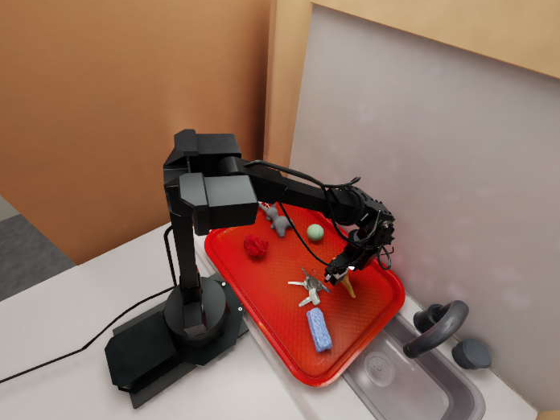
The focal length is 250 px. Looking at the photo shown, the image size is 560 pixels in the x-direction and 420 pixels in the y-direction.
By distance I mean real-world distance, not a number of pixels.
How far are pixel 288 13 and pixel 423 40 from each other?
0.220 metres

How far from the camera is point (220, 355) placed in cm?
44.8

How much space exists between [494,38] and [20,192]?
2.206 feet

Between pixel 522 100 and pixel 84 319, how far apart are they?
75.3 cm

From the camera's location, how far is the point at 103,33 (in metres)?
0.327

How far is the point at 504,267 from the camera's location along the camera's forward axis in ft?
1.291

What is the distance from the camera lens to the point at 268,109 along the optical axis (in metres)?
0.532

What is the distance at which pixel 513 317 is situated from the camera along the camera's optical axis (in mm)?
416

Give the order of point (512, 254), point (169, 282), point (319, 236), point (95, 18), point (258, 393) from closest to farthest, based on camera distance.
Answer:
point (95, 18) < point (512, 254) < point (258, 393) < point (169, 282) < point (319, 236)

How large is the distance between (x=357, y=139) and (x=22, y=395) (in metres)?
0.722

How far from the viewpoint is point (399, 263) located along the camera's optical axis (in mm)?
553

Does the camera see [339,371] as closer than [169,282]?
Yes

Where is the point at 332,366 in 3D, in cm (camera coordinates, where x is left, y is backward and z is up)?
(-9.3, -45.2, -28.1)

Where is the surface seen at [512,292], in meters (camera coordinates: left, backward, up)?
(-0.356, -0.401, -0.127)

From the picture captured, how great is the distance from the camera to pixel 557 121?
285mm

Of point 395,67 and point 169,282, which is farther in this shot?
point 169,282

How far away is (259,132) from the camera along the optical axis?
635 millimetres
